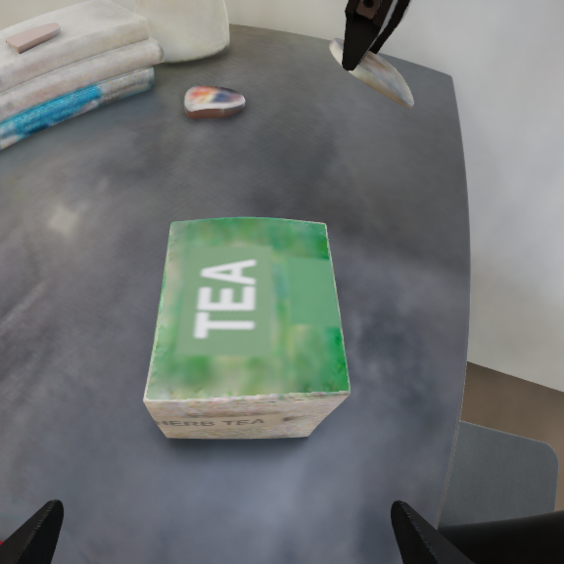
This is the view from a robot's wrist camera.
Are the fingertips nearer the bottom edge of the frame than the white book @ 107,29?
Yes.

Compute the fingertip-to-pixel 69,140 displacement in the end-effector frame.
0.152 m to the left, 0.118 m up and 0.293 m forward in the hand's frame.

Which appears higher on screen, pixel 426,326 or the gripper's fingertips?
In the frame, pixel 426,326 appears higher than the gripper's fingertips.

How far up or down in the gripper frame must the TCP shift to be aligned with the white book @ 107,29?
Looks like 0.235 m up.

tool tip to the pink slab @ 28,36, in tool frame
About 0.200 m to the left, 0.235 m up and 0.291 m forward.

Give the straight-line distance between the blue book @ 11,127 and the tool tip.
Estimated at 0.382 m.

